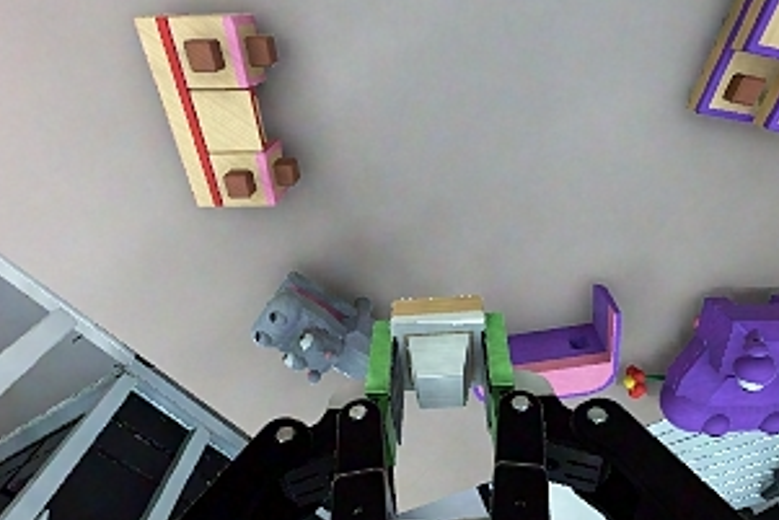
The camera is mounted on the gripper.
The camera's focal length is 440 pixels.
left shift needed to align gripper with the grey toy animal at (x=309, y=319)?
yep
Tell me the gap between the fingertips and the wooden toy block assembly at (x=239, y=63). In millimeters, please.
The gap between the jaw tips and the wooden toy block assembly at (x=239, y=63) is about 177 mm.
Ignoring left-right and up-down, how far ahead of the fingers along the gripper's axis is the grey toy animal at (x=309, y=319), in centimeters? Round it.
Moving straight along its axis, the tool tip reaches the level of the grey toy animal at (x=309, y=319) after 10 cm.
